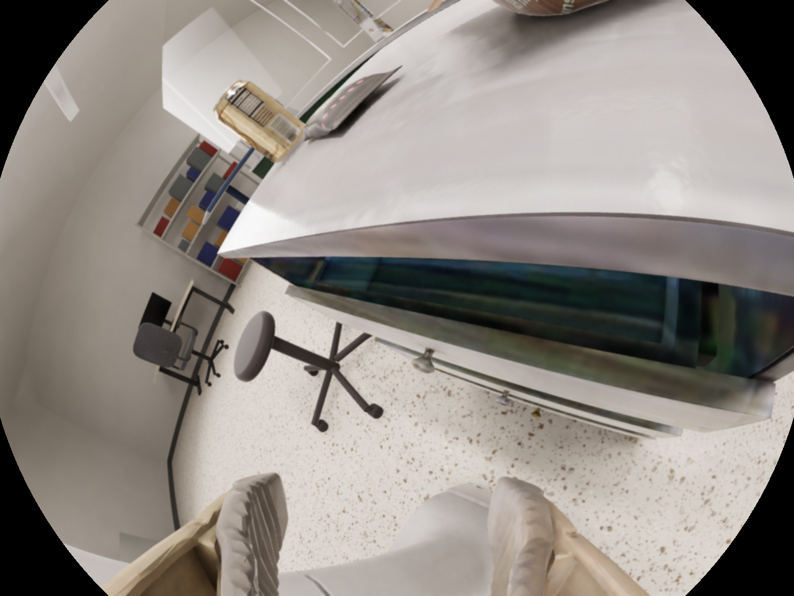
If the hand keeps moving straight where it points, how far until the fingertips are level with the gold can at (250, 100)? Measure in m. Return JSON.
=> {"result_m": 0.145}
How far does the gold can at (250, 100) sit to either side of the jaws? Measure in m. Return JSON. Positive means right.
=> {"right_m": -0.167}
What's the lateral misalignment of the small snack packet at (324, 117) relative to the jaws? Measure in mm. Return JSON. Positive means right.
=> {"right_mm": -51}
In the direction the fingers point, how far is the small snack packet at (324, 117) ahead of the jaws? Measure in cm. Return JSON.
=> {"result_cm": 8.2}
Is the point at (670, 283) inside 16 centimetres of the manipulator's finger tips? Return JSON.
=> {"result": false}
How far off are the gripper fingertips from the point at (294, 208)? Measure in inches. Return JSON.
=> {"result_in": 5.7}
